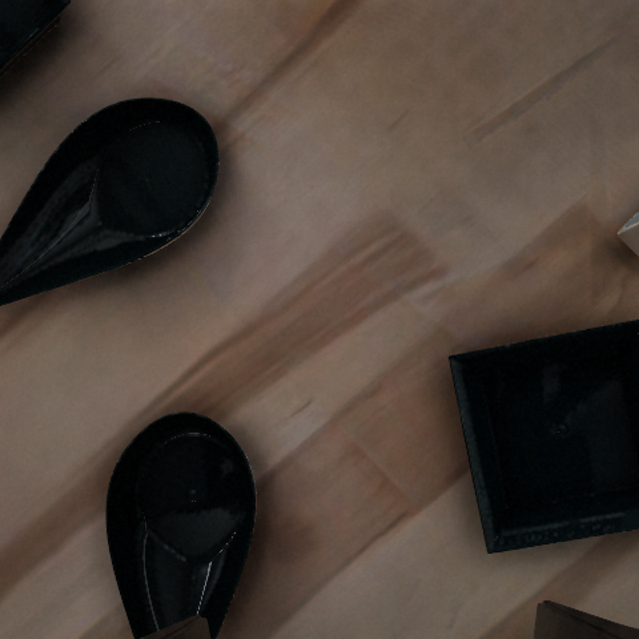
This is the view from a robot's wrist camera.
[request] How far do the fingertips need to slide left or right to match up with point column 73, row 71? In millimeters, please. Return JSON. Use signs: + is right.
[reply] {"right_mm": -100}
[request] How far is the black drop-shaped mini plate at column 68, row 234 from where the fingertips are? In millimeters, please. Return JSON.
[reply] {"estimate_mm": 161}
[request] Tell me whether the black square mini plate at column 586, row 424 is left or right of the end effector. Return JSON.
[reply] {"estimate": "right"}
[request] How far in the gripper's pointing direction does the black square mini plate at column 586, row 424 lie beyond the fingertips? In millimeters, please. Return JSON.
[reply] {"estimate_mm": 72}
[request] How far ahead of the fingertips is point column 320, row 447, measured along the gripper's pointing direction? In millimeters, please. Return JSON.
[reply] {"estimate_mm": 80}
